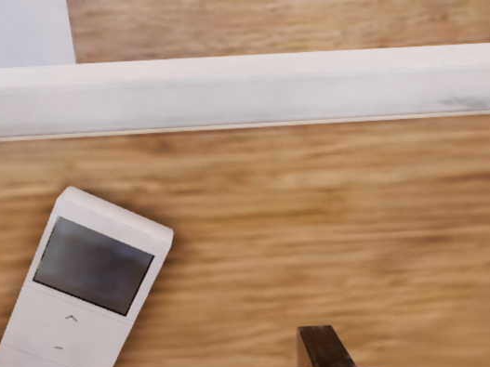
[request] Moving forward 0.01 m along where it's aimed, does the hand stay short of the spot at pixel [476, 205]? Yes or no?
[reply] yes
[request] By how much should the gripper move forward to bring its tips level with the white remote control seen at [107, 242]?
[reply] 0.017 m
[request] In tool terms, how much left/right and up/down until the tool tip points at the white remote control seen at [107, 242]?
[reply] left by 0.069 m / up by 0.035 m
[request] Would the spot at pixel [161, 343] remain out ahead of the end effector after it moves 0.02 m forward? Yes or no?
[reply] yes
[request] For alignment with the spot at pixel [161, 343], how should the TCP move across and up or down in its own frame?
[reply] left by 0.055 m / down by 0.013 m
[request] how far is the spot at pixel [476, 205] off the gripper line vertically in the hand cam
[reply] up by 0.044 m
